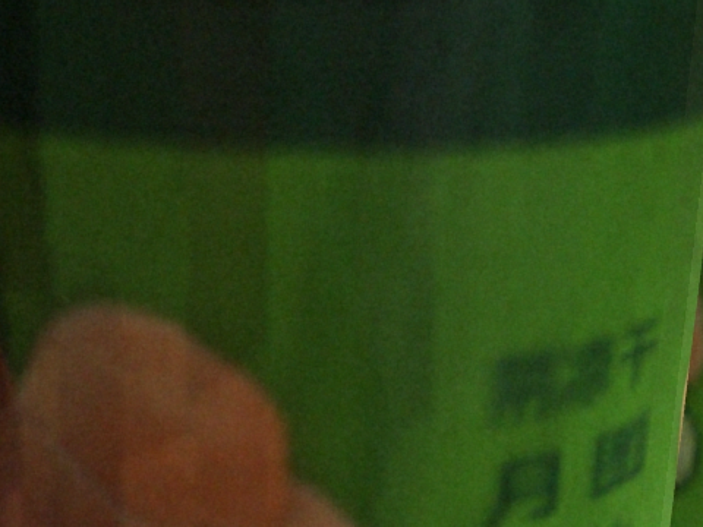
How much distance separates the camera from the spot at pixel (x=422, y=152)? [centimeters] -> 6.8 cm.
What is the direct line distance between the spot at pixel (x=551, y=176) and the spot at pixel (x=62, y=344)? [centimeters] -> 3.6 cm.
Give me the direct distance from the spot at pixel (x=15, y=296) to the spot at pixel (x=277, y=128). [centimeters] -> 2.5 cm.
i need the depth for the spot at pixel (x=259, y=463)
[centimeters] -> 7.4 cm.
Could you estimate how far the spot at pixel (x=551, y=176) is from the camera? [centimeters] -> 7.2 cm.
